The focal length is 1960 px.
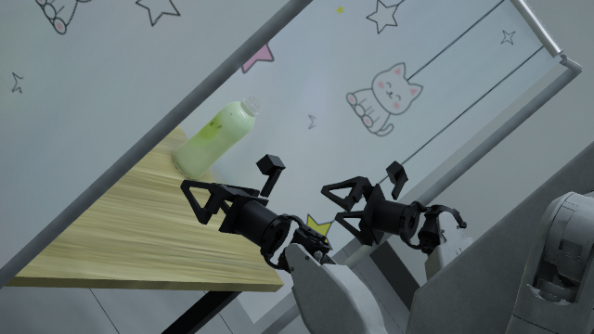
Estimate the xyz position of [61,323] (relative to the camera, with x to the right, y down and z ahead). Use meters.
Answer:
(-0.562, 0.374, 4.690)

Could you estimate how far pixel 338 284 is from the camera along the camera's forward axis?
2941 millimetres

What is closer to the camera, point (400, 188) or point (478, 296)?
point (478, 296)

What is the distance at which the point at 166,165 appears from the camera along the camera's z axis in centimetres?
375.7

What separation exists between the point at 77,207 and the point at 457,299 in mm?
642

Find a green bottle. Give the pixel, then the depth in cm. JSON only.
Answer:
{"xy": [198, 158], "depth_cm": 377.4}

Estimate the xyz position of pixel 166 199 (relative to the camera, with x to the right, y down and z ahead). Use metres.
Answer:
(-0.242, 0.059, 3.643)

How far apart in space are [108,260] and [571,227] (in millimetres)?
844

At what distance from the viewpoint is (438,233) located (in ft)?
11.179

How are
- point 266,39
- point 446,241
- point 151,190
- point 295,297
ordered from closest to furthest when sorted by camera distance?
point 266,39 → point 295,297 → point 446,241 → point 151,190

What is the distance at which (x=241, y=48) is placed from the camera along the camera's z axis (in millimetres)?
2705

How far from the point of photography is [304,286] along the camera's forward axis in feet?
9.720

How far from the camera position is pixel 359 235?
139.74 inches

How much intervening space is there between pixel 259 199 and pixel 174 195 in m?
0.631

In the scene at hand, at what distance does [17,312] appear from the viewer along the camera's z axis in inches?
179.47

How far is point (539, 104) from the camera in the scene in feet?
12.084

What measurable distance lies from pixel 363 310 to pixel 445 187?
0.862 metres

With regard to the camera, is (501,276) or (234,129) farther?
(234,129)
